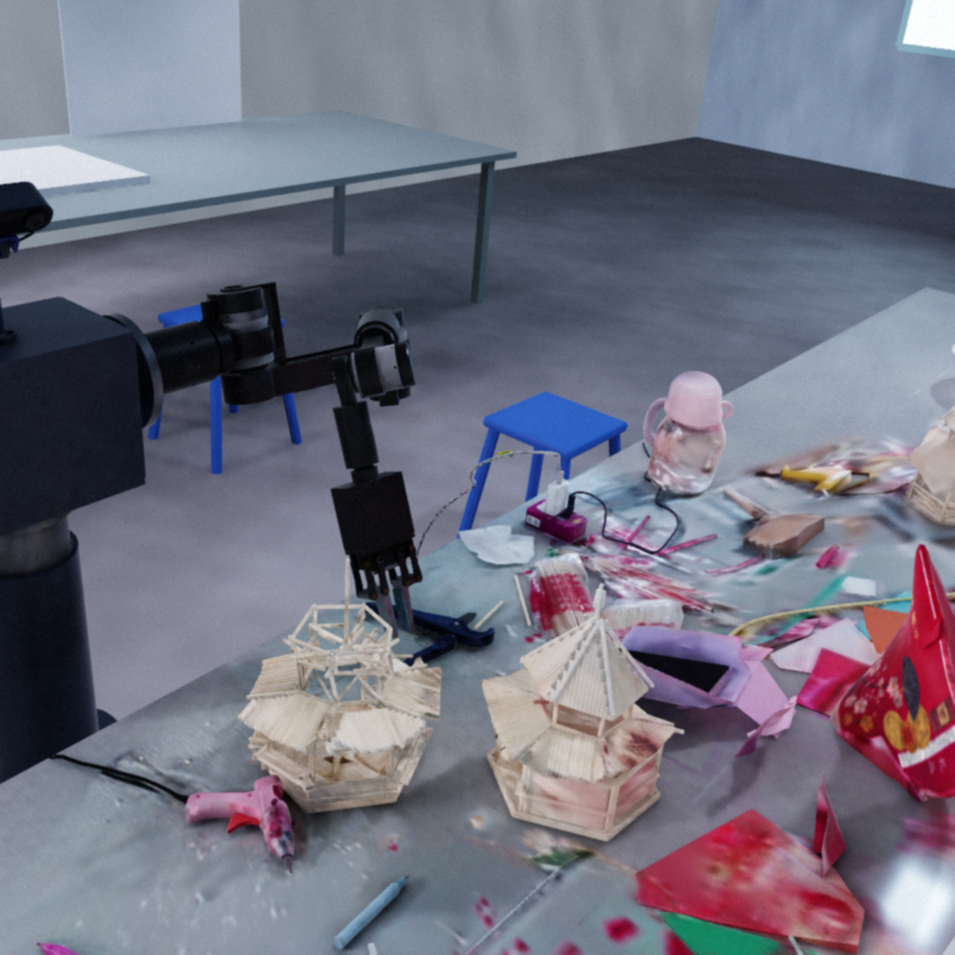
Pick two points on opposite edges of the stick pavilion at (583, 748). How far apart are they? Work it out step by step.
True size ≈ 23.3 cm
Edge pixels: (530, 651), (626, 825)
Apparent size = √((626 - 530)² + (825 - 651)²) = 199 px
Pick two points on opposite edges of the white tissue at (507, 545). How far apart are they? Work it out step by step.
True size ≈ 11.5 cm
Edge pixels: (465, 545), (533, 545)
Apparent size = 533 - 465 = 68 px
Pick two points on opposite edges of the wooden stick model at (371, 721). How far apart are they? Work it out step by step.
True size ≈ 20.5 cm
Edge pixels: (289, 654), (418, 760)
Apparent size = √((418 - 289)² + (760 - 654)²) = 167 px
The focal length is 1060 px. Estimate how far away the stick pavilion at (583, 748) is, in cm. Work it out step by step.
Depth = focal length · true size / apparent size = 1060 · 23.3 / 199 = 124.1 cm
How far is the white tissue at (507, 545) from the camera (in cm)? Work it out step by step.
Depth = focal length · true size / apparent size = 1060 · 11.5 / 68 = 179.3 cm
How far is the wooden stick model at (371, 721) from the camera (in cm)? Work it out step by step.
Depth = focal length · true size / apparent size = 1060 · 20.5 / 167 = 130.1 cm
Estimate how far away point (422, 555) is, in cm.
314.0
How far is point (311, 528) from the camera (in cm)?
322.7
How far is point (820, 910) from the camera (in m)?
1.139
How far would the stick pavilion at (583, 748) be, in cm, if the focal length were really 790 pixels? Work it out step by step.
Depth = focal length · true size / apparent size = 790 · 23.3 / 199 = 92.5 cm
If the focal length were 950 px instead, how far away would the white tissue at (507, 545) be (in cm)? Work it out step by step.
Depth = focal length · true size / apparent size = 950 · 11.5 / 68 = 160.7 cm
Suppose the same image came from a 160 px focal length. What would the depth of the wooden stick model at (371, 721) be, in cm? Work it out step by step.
Depth = focal length · true size / apparent size = 160 · 20.5 / 167 = 19.6 cm
